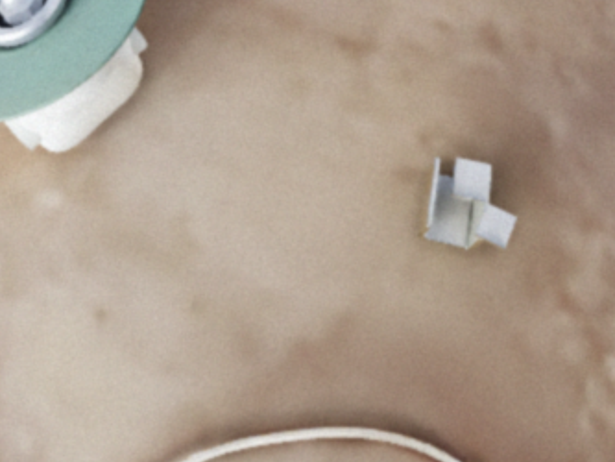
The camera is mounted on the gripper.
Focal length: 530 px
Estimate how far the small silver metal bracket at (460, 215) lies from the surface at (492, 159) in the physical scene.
3.6 cm.

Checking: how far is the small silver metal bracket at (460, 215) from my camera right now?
23.0 cm.

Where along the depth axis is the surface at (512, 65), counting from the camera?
26.0 cm.

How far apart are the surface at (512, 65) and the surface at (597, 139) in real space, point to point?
5.9 cm.

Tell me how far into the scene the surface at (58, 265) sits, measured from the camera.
22.4 cm.

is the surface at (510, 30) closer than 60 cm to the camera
Yes.

